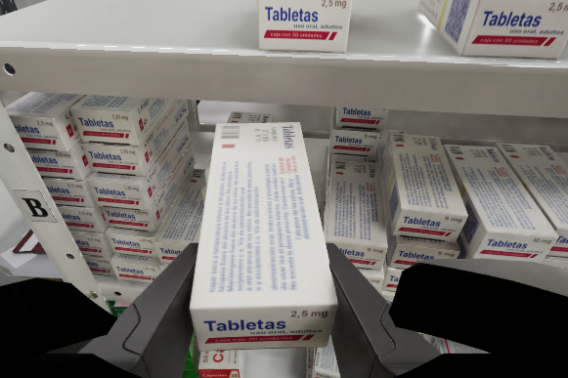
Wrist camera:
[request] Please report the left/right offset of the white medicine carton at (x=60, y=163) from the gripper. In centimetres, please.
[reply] left by 14.6 centimetres
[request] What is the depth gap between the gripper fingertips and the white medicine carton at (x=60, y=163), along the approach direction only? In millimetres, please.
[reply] ~131 millimetres
